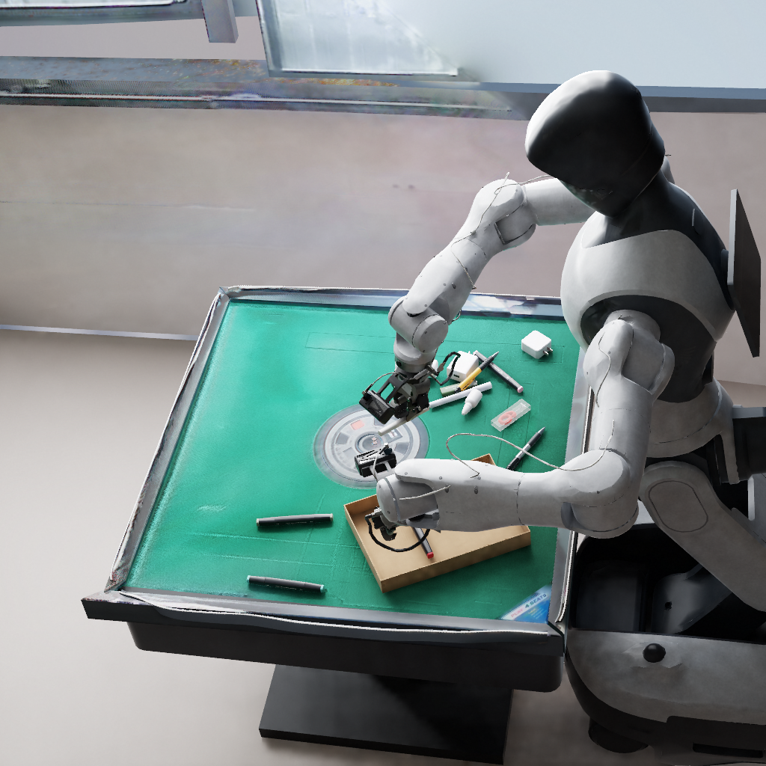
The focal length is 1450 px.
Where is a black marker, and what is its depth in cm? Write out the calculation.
Location: (282, 522)
Endpoints: (256, 522), (333, 517)
Apparent size = sqrt((333 - 256)^2 + (522 - 517)^2) = 77 px
True size: about 15.4 cm
Distance from the camera = focal length * true size / apparent size = 1450 * 15.4 / 77 = 290.0 cm
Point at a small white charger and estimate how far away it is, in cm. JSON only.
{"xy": [530, 345], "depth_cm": 314.7}
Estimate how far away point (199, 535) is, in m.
2.901
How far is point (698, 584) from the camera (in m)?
3.257
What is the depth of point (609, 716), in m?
3.126
